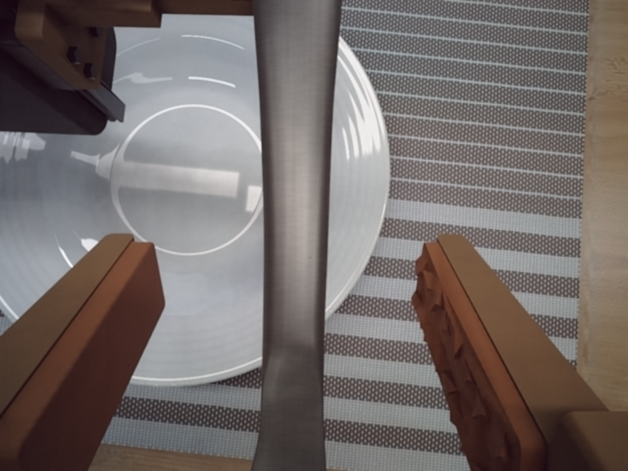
- Checking: how far is the silver knife @ 300,222 from my camera right now?
- 8 centimeters
- Could you check if the spot at pixel 243,174 is closer to the camera than 30 centimeters?
- yes
- Compare the depth of the spot at pixel 321,229 and the spot at pixel 120,79. Which is farther?
- the spot at pixel 120,79
